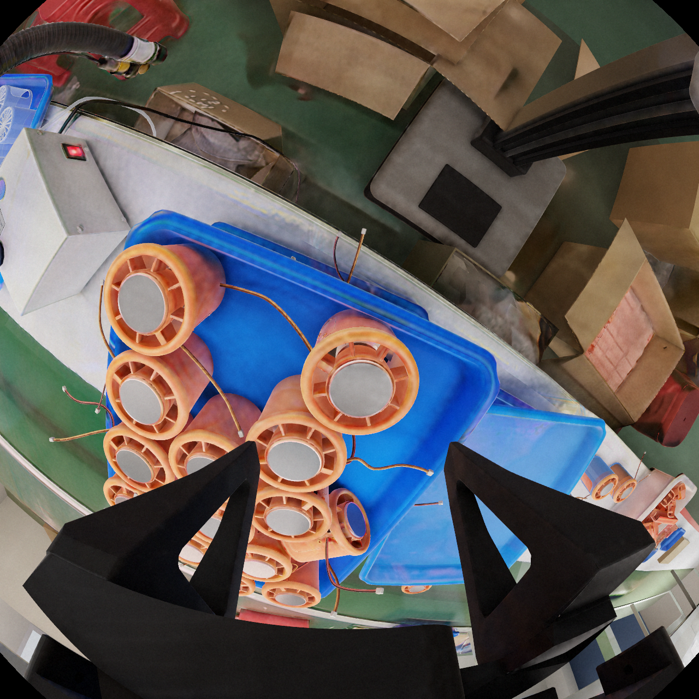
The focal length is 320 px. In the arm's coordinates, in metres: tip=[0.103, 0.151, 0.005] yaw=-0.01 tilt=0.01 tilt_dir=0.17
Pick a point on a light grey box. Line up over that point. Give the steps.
Light grey box: pixel (64, 240)
Where the gripper would land: (351, 400)
Offset right in the image ≈ -0.247 m
Offset up in the image ≈ 0.094 m
Image right, in the arm's axes = (cos(yaw), sin(yaw)) = (cos(-0.01), sin(-0.01)) = (1.000, -0.010)
Image up, in the arm's axes = (-sin(yaw), cos(yaw)) = (0.010, 1.000)
Move = offset right × image right + offset up × image up = -0.247 × (1.000, -0.010) + 0.094 × (0.010, 1.000) = (-0.246, 0.096) m
Goal = tip + move = (0.103, 0.151) + (-0.246, 0.096) = (-0.143, 0.247) m
Length of the move = √((-0.246)² + 0.096²) = 0.264 m
Already lined up (within 0.02 m)? 0.264 ≥ 0.02, so no
